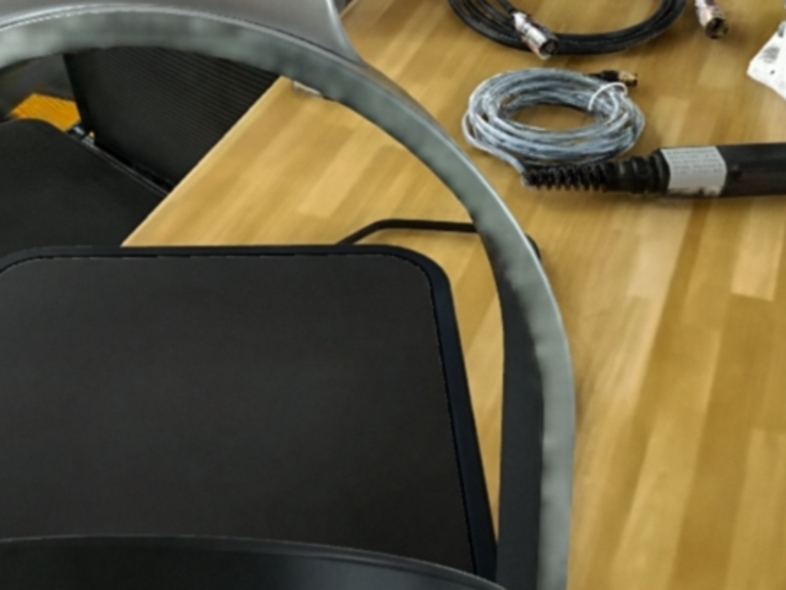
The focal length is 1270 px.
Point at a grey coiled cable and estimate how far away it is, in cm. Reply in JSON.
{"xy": [543, 142], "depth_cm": 97.1}
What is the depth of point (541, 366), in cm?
17.4
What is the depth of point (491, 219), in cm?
16.9
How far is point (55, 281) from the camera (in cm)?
31.5
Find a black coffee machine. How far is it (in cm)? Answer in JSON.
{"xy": [328, 472], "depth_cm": 26.2}
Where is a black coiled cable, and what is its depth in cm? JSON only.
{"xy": [714, 22], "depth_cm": 117.3}
